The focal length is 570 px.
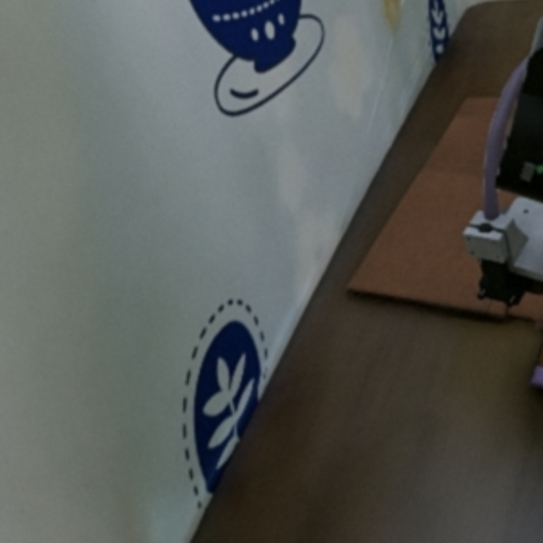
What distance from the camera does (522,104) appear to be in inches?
6.64

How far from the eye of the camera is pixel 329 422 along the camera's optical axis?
39.8 centimetres

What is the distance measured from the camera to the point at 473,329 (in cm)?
40.0

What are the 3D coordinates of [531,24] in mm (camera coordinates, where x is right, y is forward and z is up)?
(370, 731, 383)

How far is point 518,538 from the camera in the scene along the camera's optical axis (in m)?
0.28

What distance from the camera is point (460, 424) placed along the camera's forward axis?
1.148ft

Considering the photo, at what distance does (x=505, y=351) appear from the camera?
1.226 ft

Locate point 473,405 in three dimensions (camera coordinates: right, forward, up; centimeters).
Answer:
(13.6, 35.5, -8.9)

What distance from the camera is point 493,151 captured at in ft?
0.80

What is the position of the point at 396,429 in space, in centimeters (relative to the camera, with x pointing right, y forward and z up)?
(8.5, 36.9, -10.8)

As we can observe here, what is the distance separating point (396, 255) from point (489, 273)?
21.3 cm

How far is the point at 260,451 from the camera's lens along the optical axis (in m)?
0.41

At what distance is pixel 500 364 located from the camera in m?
0.37
